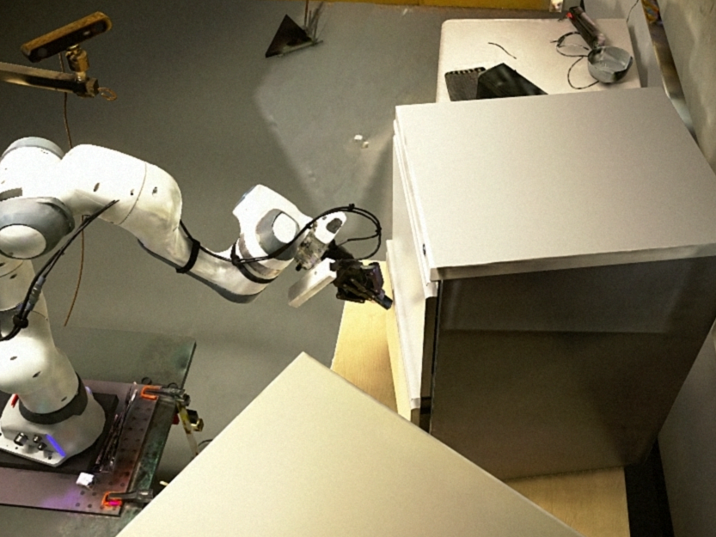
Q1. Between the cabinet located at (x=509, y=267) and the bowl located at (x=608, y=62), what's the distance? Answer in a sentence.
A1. It's about 2.07 m.

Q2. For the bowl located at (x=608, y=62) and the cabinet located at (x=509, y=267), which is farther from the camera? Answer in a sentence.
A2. That's the bowl.

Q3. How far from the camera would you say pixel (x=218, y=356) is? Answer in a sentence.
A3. Pixel (x=218, y=356) sits about 2.93 m away.

